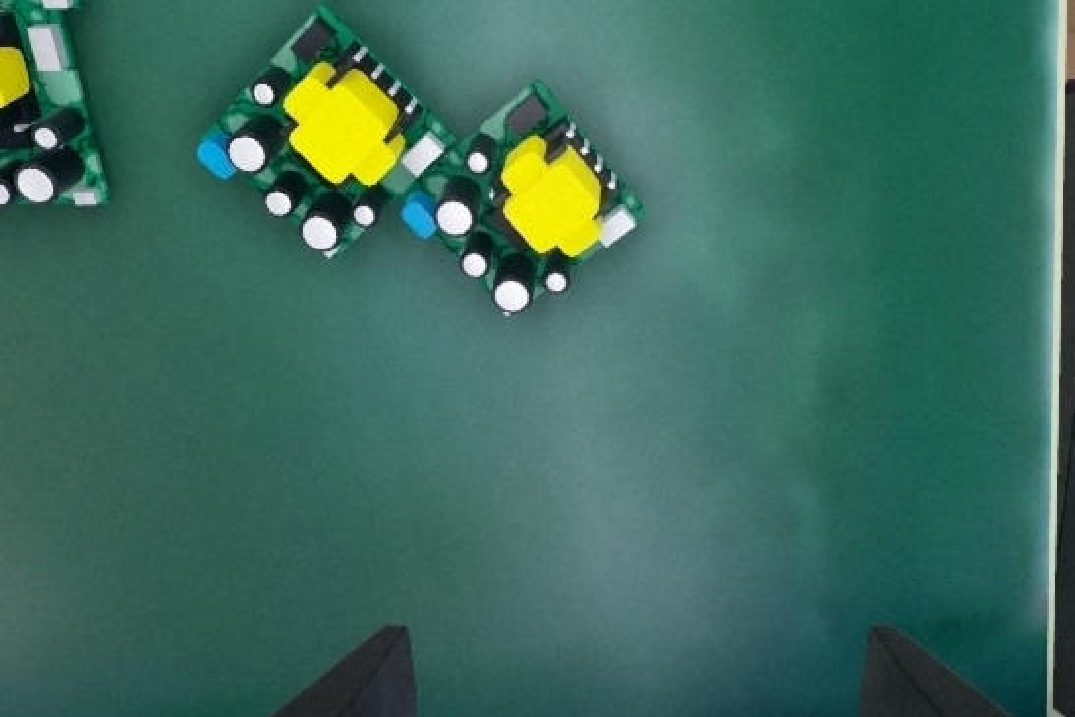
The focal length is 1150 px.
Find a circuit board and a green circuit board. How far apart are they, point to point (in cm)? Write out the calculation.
Circuit board: pixel (358, 136), depth: about 19.6 cm
Green circuit board: pixel (529, 169), depth: about 20.1 cm
Gap in the image plane: about 2.9 cm
Depth gap = 20.1 - 19.6 = 0.5 cm
Total distance = sqrt(gap in the image plane^2 + depth gap^2) = sqrt(2.9^2 + 0.5^2) = 2.9 cm
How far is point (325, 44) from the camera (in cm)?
20.0
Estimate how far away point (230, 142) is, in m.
0.202
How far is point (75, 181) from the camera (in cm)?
21.4
